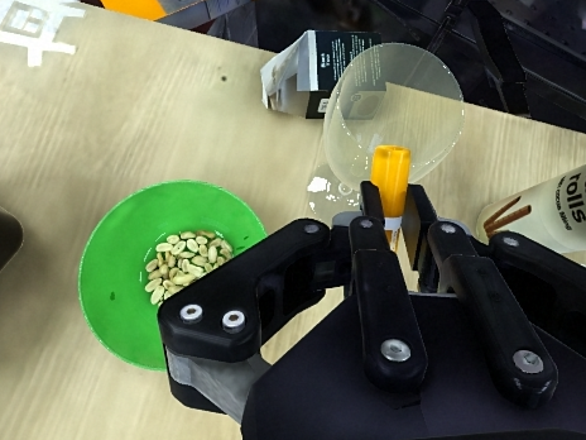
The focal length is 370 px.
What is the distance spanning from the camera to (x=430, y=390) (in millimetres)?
74

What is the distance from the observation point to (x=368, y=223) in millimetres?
123

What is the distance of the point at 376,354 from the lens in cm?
7.1

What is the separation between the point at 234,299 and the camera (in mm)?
93

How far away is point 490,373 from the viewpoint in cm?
7.4

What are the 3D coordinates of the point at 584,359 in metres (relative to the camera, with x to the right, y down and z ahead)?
(0.063, 0.030, 0.078)

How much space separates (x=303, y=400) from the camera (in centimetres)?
7.1

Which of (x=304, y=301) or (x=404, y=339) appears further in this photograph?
(x=304, y=301)

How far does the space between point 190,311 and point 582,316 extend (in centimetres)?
11.1

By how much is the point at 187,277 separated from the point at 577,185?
34.1 centimetres

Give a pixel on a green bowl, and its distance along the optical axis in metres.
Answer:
[119,277], 0.360 metres

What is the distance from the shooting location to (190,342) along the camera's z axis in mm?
85

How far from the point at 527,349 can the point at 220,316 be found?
0.212ft

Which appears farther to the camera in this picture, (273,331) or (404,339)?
(273,331)

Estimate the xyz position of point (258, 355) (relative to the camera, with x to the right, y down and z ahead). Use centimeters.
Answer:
(-0.7, 3.0, 8.7)

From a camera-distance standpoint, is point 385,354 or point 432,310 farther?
point 432,310

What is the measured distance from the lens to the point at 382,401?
0.071 metres

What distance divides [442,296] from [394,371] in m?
0.036
